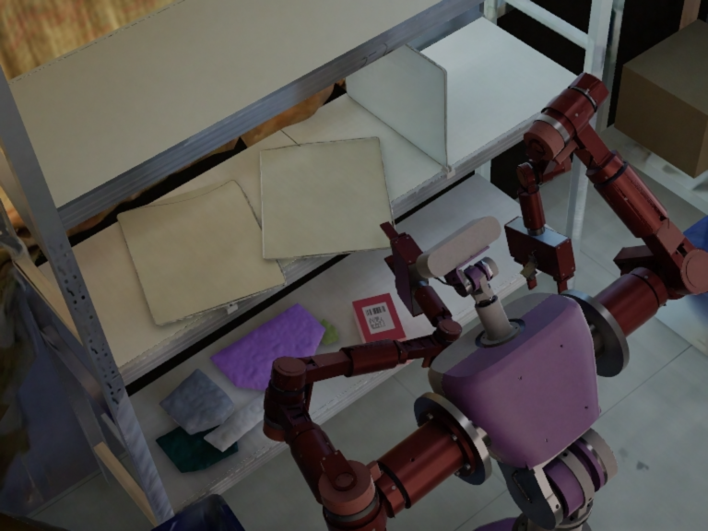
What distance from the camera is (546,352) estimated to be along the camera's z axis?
1.748 m

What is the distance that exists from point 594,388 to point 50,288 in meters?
1.154

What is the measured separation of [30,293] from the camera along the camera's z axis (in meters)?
2.477

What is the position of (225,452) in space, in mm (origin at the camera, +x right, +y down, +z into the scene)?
(-334, 484, 2758)

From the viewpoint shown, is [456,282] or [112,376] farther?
[112,376]

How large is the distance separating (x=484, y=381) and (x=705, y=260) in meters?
0.507

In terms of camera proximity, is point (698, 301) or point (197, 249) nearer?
point (197, 249)

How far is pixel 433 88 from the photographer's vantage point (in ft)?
7.914

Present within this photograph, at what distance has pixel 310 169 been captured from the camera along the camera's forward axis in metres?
2.572

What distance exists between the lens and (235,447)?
9.072 ft

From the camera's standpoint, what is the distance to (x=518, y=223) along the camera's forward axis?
7.548 feet

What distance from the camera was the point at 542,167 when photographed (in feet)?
7.079

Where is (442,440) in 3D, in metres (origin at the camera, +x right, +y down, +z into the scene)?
(0.143, 0.283, 1.722)

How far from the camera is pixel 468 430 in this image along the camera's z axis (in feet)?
5.557

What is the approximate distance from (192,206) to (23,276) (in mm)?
427

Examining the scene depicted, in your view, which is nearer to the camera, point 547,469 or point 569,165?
point 547,469

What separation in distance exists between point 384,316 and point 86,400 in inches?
32.84
